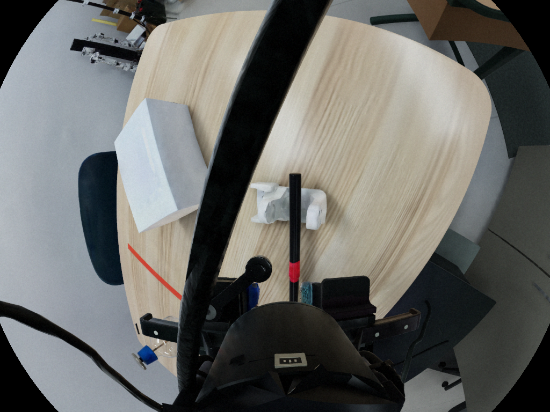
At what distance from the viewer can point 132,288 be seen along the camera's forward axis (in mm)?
504

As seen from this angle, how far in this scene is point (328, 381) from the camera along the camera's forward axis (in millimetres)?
32

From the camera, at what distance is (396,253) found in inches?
7.89

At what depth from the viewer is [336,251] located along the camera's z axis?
0.229 m

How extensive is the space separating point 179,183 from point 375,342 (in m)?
0.642

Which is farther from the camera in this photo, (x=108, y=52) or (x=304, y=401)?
(x=108, y=52)

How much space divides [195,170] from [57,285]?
109.4 centimetres

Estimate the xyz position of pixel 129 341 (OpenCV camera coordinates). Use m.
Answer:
(-0.831, 0.779, 0.787)

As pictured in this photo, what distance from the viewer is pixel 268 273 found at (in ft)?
0.301

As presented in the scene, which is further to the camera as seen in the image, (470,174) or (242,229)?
(242,229)

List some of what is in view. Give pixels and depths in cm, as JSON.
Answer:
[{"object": "black rod", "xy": [294, 226], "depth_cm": 20.4}, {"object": "stopper", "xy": [145, 353], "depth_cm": 30.0}, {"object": "white plastic holder", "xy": [270, 208], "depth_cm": 19.5}, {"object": "white box", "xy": [156, 135], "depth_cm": 20.7}]

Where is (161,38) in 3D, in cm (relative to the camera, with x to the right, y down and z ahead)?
(-22.2, -32.8, 26.6)

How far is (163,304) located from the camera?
43.2cm

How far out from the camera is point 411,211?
0.186 metres

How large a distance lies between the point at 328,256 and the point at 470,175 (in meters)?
0.192

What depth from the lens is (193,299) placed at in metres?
0.033

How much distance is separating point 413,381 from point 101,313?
7.045 feet

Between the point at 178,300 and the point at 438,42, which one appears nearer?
the point at 178,300
